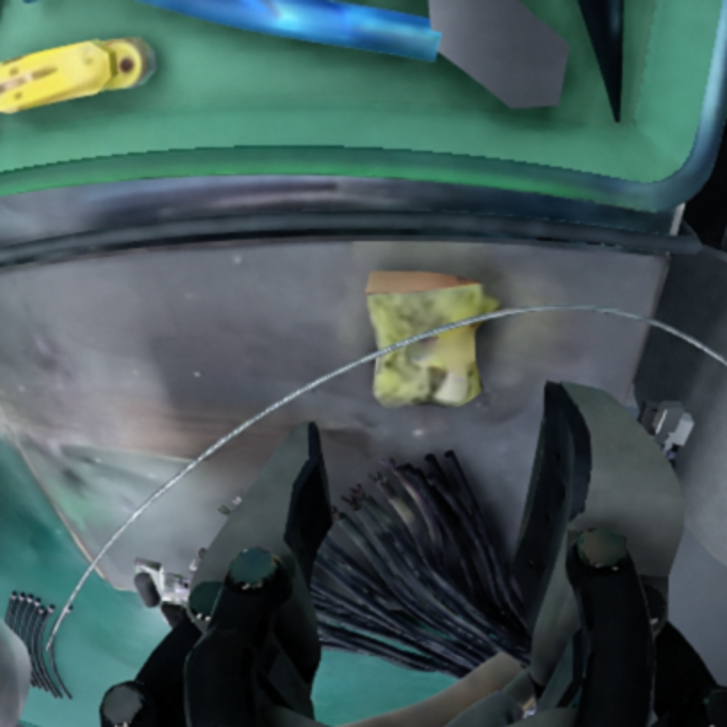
Am I closer to the yellow cutter or to point <465, 45>?
Answer:
point <465, 45>
Am I closer to point <571, 337> or to point <635, 128>?
Answer:
point <571, 337>
